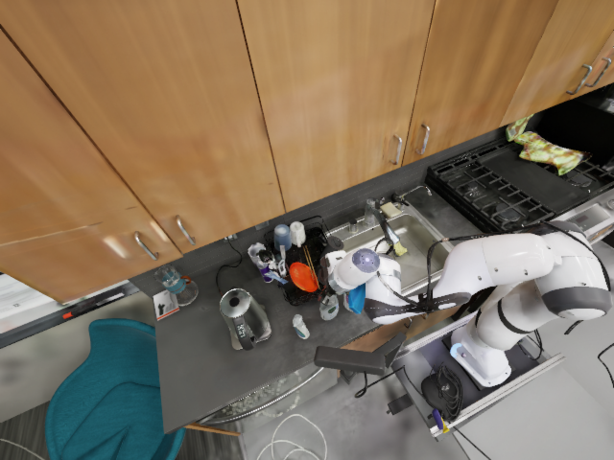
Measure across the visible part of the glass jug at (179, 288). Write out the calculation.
Physical size ≈ 21.3 cm
Edge pixels: (159, 268), (192, 301)
Apparent size = √((192 - 159)² + (301 - 268)²) = 47 px
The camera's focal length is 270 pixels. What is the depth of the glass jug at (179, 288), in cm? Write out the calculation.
Distance from the camera = focal length · physical size / apparent size = 270 · 21.3 / 47 = 122.4 cm
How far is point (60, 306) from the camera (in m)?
1.35
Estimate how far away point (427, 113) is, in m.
0.86
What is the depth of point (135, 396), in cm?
149.7
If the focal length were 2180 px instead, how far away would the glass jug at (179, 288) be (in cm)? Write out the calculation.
Distance from the camera = focal length · physical size / apparent size = 2180 · 21.3 / 47 = 988.0 cm
